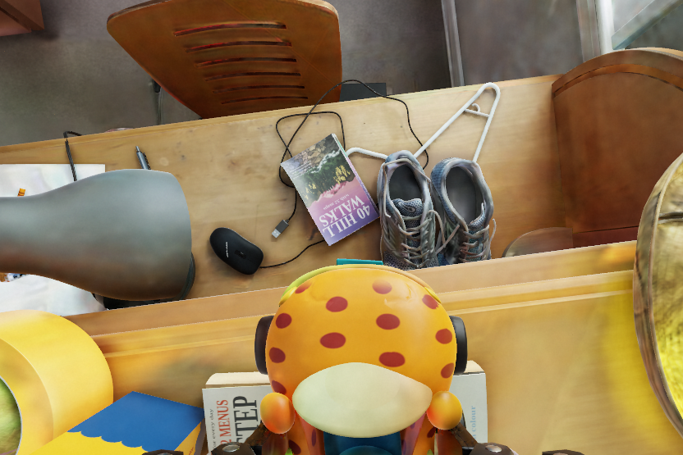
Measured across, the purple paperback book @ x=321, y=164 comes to 10.9 cm.
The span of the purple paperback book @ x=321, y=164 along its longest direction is 16.8 cm.
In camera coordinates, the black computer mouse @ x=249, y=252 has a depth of 63.1 cm.
